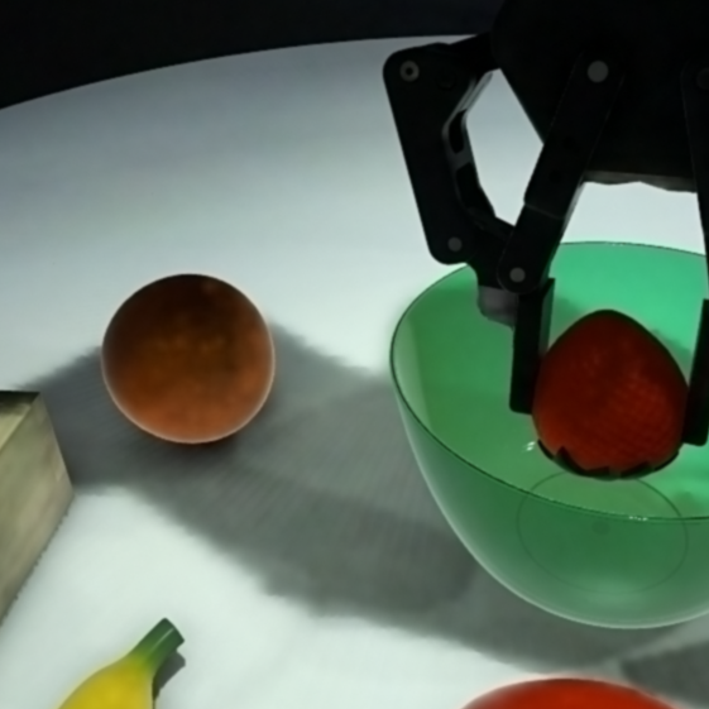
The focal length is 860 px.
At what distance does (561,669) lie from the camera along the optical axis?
27.5cm

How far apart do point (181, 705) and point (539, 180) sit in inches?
7.62

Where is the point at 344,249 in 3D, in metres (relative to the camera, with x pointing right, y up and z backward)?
(-0.006, 0.064, -0.521)

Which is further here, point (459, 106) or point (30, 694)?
point (30, 694)

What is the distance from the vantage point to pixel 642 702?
190 millimetres

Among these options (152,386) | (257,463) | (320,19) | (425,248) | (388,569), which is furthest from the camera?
(320,19)

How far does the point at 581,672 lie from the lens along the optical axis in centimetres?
27.3

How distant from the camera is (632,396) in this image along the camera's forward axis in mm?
231

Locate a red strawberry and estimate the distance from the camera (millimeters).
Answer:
(594, 418), 234 millimeters

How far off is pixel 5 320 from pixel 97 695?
0.280 metres

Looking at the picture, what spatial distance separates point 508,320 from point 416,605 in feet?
0.374

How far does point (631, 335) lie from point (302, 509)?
15.8 cm

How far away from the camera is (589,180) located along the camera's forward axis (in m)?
0.220

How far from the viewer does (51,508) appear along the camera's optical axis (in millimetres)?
337

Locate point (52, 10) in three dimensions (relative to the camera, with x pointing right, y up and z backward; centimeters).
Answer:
(-38.9, 44.4, -112.5)

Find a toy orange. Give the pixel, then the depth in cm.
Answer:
(197, 374), 33.9 cm

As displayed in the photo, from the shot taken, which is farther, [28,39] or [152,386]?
[28,39]

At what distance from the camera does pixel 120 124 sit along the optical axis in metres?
0.727

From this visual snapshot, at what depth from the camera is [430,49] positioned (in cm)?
22.3
